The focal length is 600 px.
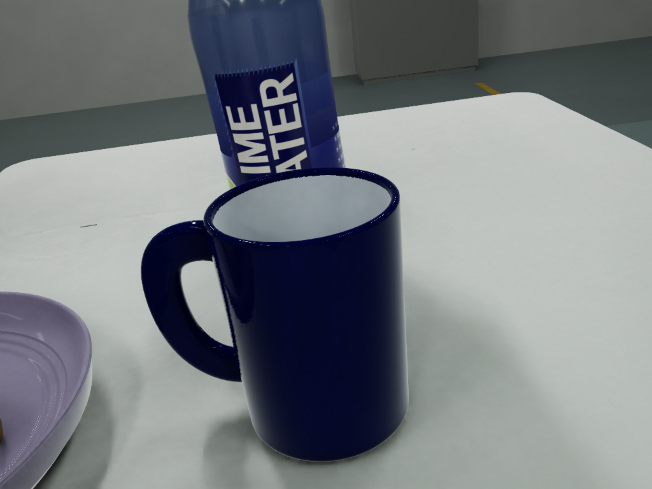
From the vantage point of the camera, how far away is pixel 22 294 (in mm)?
327

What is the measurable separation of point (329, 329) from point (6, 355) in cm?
20.4

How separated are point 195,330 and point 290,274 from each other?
7.9 centimetres

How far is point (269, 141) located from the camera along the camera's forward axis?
1.067ft

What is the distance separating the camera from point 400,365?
0.230 m

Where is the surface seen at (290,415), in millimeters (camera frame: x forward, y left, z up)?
(220, 13, -63)

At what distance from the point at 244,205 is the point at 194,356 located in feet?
0.227

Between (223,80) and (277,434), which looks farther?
(223,80)

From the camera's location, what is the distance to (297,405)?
0.711ft

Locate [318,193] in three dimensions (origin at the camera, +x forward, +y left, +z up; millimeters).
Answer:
(250, 3, 21)

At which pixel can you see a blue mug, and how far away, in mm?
(295, 242), 186 mm

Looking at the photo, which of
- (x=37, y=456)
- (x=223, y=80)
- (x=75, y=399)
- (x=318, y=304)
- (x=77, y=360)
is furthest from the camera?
(x=223, y=80)

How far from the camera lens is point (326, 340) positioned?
203 millimetres

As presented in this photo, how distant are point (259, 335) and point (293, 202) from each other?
67mm

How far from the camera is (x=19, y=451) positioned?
0.811 feet

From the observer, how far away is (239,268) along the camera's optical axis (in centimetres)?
19.7

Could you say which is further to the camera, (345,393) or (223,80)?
(223,80)

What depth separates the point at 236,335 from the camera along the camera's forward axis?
219 millimetres
